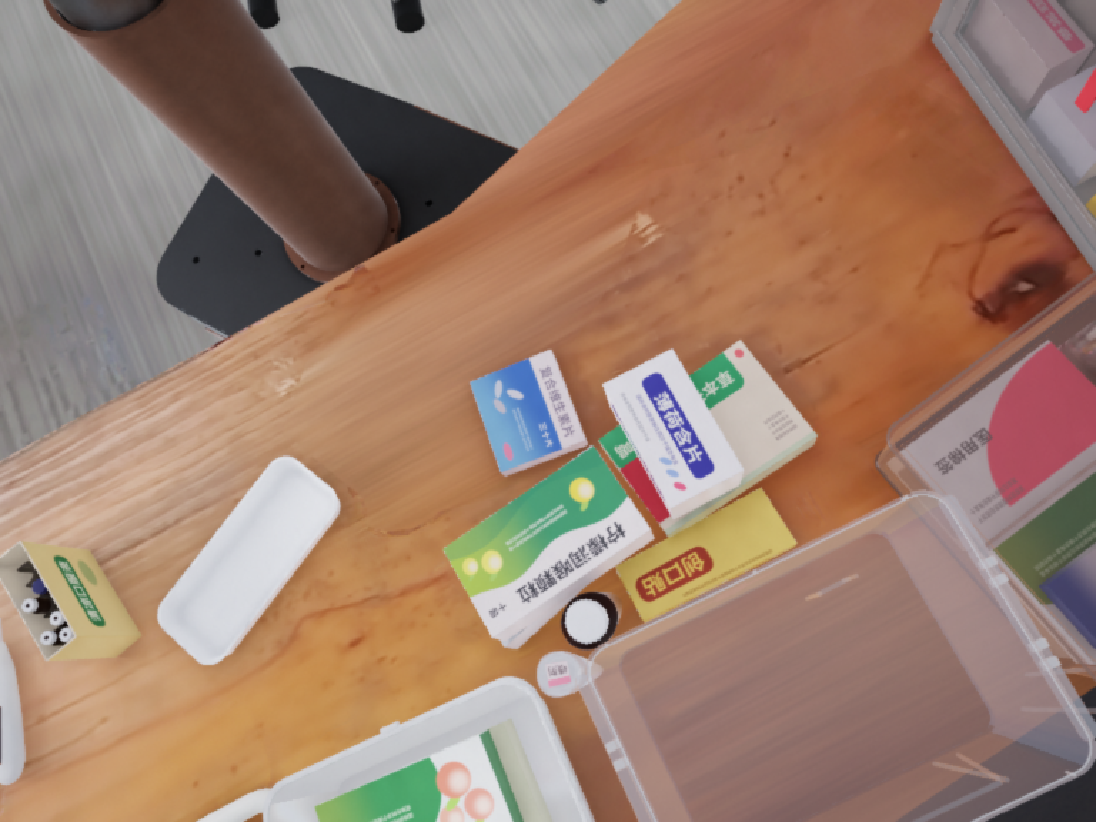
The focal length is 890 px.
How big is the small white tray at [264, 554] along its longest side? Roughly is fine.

0.18m

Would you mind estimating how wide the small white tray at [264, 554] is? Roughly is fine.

0.08m

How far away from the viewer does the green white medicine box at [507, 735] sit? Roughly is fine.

0.69m

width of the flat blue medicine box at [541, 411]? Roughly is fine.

0.08m

